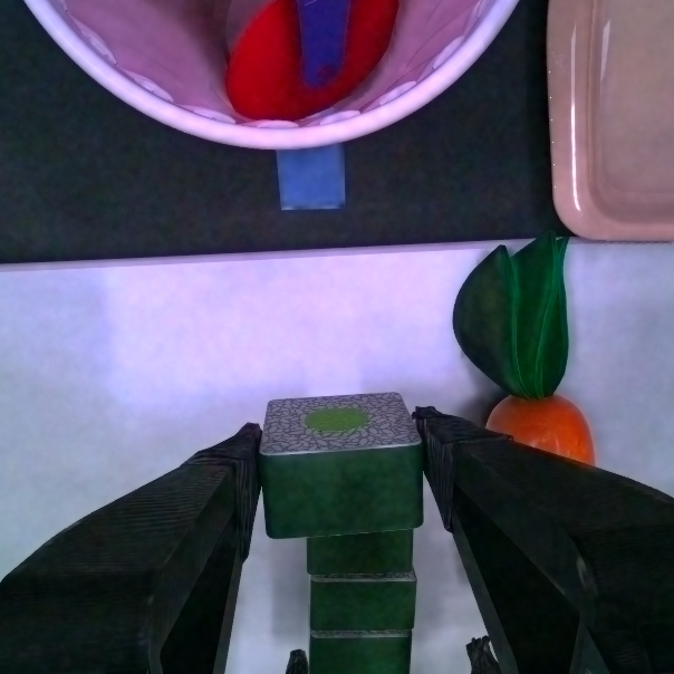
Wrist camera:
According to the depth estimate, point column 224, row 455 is 12 centimetres from the camera.
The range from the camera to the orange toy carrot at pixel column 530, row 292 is 20 centimetres.
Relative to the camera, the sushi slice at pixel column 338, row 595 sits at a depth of 20 centimetres.
